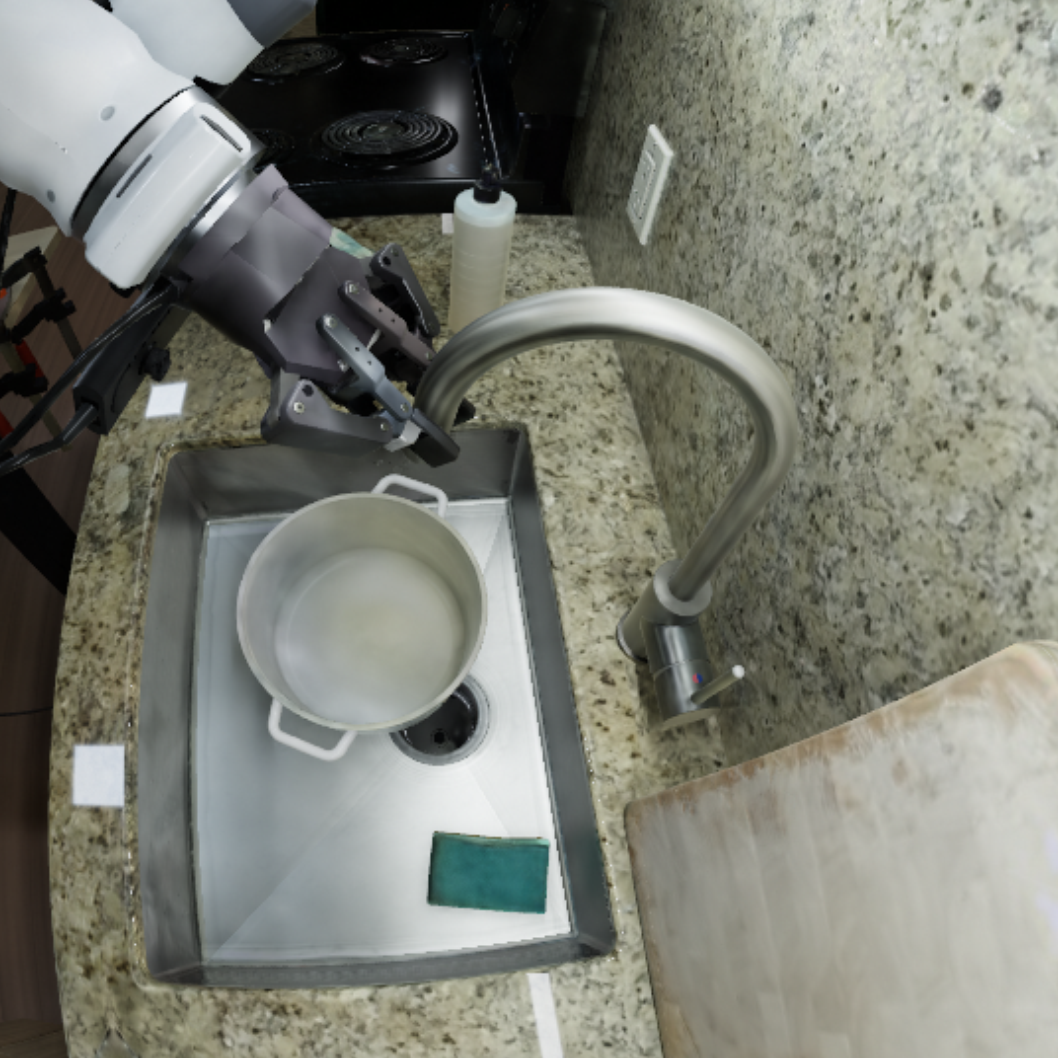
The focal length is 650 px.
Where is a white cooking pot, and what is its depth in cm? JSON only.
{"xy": [324, 624], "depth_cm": 69.8}
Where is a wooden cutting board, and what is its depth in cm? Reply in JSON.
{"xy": [962, 861], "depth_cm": 21.8}
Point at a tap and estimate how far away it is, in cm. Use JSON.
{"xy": [622, 310], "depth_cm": 26.3}
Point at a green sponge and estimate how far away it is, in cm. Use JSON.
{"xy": [502, 859], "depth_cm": 60.0}
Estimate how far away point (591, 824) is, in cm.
52.2
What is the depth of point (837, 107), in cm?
30.0
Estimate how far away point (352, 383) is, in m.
0.30
